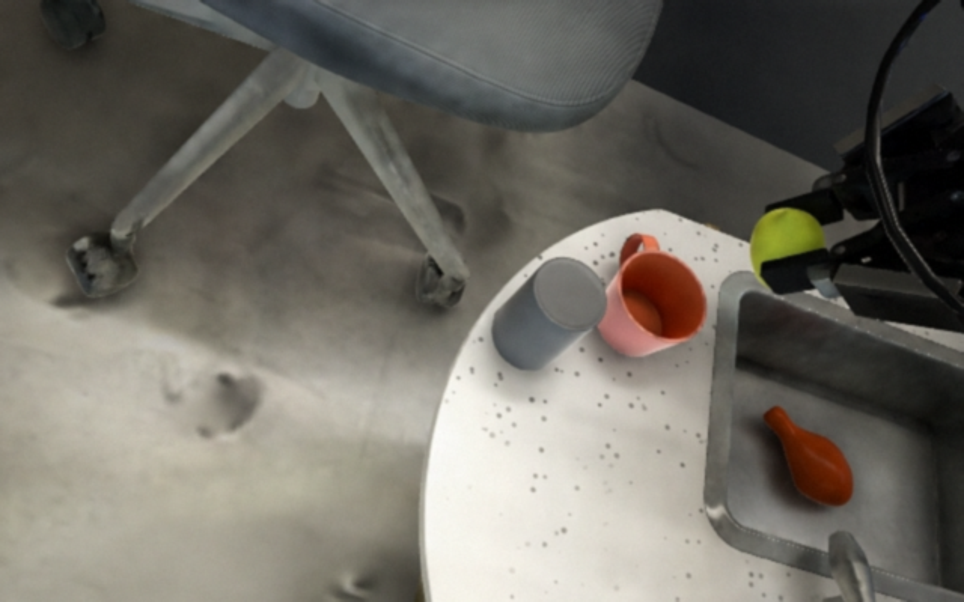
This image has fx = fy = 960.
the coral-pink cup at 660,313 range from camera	587 millimeters.
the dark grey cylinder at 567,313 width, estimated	41 millimeters.
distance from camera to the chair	758 millimeters.
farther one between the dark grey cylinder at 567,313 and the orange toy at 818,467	The orange toy.
